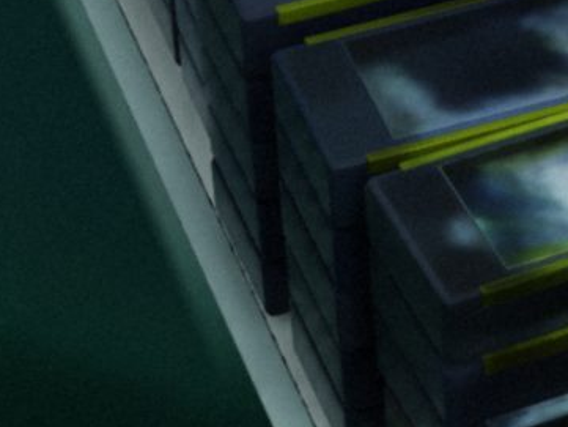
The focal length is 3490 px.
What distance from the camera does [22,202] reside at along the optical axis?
1.446m

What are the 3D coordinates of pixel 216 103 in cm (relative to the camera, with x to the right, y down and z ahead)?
(-2.7, -4.3, 136.8)

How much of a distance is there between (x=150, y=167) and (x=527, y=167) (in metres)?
0.286

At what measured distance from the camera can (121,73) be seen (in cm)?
150.2

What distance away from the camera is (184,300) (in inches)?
54.98

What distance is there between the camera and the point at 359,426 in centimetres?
130.1

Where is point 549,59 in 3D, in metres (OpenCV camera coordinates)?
(0.096, -0.055, 1.251)

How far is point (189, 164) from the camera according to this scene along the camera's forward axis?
145.4cm

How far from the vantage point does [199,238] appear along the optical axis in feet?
4.659

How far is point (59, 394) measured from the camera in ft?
4.466

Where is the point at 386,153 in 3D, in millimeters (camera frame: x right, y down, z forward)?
(36, -21, 1219)

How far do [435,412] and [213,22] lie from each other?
0.665 feet

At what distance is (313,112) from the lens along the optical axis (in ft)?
4.063

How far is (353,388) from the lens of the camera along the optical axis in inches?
50.71
